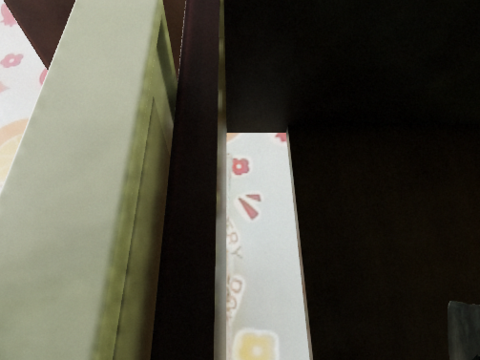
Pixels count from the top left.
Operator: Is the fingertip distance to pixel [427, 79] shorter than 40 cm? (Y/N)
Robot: Y
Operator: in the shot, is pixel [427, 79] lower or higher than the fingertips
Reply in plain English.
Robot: In the shot, pixel [427, 79] appears higher than the fingertips.
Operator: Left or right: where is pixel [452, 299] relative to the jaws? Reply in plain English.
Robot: My answer: right.
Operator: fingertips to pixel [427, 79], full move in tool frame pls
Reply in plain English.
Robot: Shift 14.8 cm right, 9.9 cm up and 19.5 cm forward.
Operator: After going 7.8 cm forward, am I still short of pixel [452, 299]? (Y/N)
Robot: Y
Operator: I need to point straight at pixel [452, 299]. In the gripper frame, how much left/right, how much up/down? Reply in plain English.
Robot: To line the gripper up with pixel [452, 299] in its own frame, it should move 15.1 cm right and 6.1 cm down.
